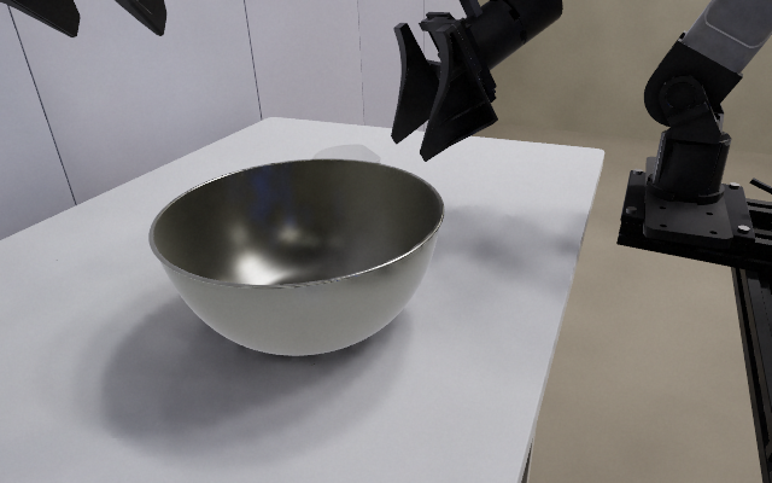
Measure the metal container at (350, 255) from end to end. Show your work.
Physical span ≈ 17.4 cm
Endpoints: (164, 268), (435, 247)
Span in the image = √((435 - 164)² + (268 - 247)²) = 272 px
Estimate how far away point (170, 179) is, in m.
0.72
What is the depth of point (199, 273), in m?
0.44
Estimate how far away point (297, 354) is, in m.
0.37
